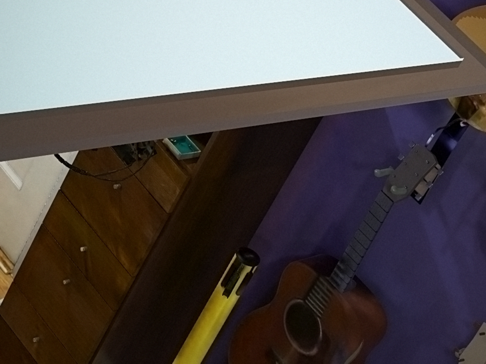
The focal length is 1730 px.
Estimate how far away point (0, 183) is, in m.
5.496
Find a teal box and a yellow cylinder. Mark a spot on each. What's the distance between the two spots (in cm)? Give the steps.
Teal box: pixel (186, 153), depth ≈ 435.8 cm
Yellow cylinder: pixel (209, 327), depth ≈ 439.2 cm
Gap in the image plane ≈ 44.8 cm
Depth gap = 439.2 − 435.8 = 3.4 cm
Distance = √(gap in the image plane² + depth gap²) = √(44.8² + 3.4²) = 44.9 cm
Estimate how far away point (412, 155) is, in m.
4.237
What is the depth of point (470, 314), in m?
4.307
